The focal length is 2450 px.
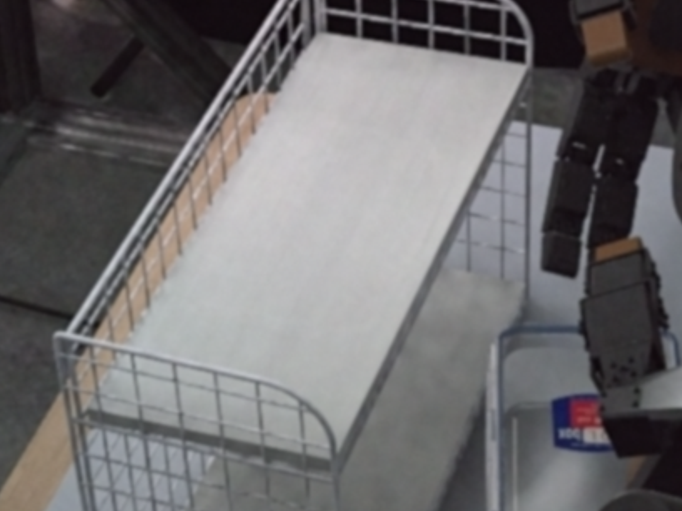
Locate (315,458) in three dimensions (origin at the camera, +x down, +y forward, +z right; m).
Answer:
(0.111, 1.338, -0.014)

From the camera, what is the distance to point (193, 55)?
2830 millimetres

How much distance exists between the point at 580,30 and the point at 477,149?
0.103 metres

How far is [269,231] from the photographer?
4.887 feet

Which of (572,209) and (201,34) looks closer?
(572,209)

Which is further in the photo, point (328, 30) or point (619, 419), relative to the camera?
point (328, 30)

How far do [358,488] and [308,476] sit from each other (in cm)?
24.2

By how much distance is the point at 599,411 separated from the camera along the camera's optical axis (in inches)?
47.49

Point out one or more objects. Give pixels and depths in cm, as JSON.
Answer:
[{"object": "white wire basket", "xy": [308, 393], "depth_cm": 137.6}]

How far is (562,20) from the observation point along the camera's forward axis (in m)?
2.979

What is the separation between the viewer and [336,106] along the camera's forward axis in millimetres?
1586

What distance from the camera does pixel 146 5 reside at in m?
2.810

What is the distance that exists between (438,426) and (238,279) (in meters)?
0.233

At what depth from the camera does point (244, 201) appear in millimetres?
1513

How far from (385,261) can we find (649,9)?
0.898 feet

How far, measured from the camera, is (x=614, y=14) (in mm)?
1490

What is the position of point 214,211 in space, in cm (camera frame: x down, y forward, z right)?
(-2.7, 150.7, -7.8)

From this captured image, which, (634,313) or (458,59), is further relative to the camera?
(458,59)
